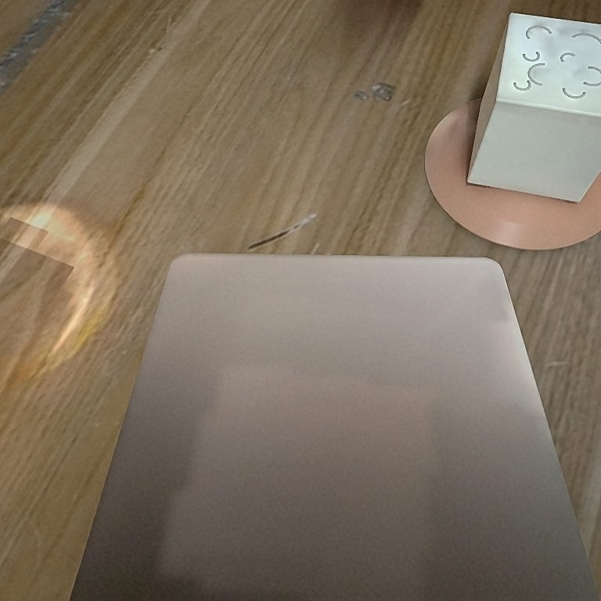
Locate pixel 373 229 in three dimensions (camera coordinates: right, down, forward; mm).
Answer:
(36, -35, 275)

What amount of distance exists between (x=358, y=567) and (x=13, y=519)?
20.6 centimetres

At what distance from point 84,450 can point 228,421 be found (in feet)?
0.59

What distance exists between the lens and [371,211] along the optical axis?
27.9 cm

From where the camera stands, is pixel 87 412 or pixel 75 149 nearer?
pixel 87 412

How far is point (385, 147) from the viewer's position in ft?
0.97

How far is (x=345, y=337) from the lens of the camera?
9.2 centimetres

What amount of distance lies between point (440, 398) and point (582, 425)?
178 mm

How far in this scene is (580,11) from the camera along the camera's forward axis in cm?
33.4

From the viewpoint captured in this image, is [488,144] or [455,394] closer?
[455,394]

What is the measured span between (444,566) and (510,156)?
0.22 metres

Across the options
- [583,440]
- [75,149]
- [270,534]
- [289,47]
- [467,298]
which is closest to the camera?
[270,534]

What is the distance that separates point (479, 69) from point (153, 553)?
12.64 inches

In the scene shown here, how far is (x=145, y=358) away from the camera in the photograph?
9.0 cm

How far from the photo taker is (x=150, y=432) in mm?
80

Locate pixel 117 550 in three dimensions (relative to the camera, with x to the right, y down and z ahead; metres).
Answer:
(-0.023, 0.031, 0.069)

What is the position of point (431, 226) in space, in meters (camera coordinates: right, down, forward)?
(0.064, -0.036, 0.274)

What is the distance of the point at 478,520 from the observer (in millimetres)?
70

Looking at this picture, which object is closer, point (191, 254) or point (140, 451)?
point (140, 451)

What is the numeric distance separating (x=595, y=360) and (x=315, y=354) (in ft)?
0.65

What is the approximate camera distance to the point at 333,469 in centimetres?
7.6

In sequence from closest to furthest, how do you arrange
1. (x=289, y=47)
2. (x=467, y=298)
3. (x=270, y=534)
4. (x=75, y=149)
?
(x=270, y=534), (x=467, y=298), (x=75, y=149), (x=289, y=47)

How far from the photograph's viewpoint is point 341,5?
34.7 cm
